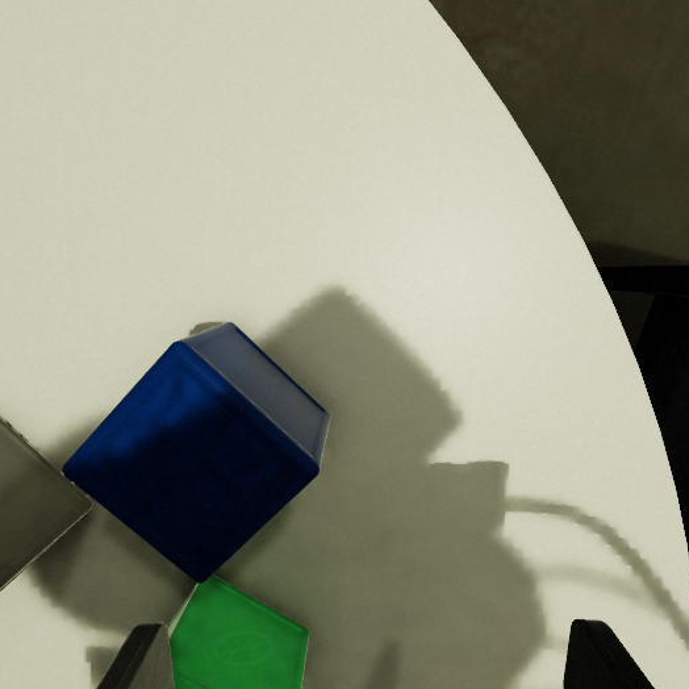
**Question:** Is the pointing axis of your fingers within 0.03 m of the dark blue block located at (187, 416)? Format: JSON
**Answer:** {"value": false}

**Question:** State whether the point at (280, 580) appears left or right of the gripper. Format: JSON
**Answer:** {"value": "left"}

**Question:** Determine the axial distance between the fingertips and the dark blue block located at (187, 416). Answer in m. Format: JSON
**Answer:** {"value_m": 0.022}

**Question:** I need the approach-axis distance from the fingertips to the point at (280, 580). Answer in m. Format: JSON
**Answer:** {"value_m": 0.074}

